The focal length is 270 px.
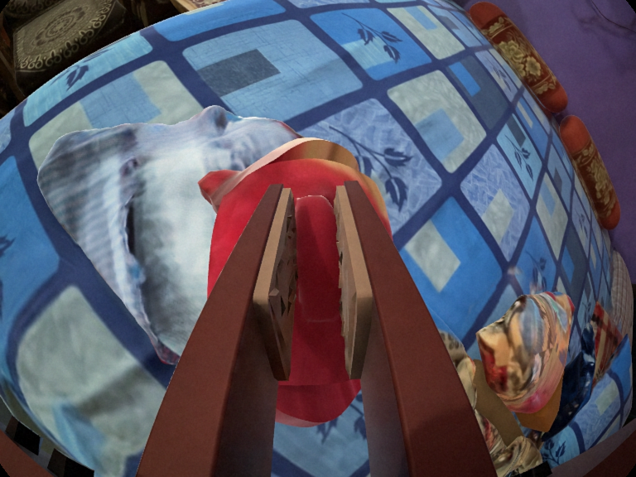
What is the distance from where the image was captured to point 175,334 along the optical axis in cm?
19.8

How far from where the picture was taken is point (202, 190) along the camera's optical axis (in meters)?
0.160

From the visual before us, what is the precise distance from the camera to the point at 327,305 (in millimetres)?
59

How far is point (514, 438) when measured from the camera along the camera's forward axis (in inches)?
13.00

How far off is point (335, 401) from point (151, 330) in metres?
0.167

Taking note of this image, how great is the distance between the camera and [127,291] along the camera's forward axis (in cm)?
17.9

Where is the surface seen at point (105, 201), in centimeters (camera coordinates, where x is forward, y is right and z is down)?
(19.4, -19.8, -3.4)

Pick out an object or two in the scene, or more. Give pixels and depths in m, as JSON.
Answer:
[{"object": "orange bolster pillow", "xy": [546, 84], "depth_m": 0.692}]

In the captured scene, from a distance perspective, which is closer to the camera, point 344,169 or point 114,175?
point 344,169

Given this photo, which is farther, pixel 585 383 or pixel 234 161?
pixel 585 383

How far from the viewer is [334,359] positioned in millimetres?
71

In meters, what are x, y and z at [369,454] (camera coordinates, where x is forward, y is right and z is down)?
(0.031, 0.008, 0.033)

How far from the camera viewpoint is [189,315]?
205 millimetres

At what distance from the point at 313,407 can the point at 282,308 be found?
0.213 ft

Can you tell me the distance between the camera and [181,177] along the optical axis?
0.692ft

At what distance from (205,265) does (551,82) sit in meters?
1.362

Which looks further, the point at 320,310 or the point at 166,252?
the point at 166,252

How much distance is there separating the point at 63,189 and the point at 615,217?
5.867ft
